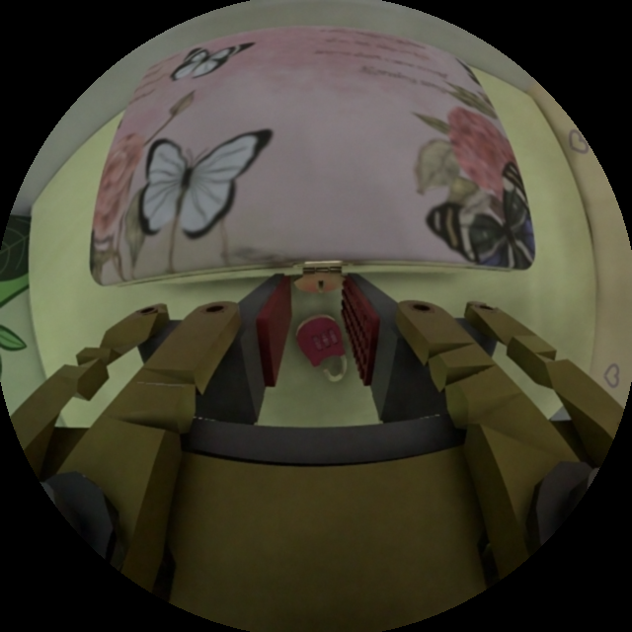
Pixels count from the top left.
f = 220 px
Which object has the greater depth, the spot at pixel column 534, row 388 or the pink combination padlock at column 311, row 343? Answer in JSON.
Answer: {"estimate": "spot at pixel column 534, row 388"}
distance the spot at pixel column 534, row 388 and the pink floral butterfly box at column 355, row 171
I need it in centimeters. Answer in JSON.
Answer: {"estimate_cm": 33.5}
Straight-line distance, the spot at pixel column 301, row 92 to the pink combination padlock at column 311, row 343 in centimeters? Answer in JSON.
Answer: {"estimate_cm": 14.8}
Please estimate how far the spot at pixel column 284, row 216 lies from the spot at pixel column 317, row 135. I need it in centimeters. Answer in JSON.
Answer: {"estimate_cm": 3.9}
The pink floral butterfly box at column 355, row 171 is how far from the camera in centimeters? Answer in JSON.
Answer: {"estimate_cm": 7.1}
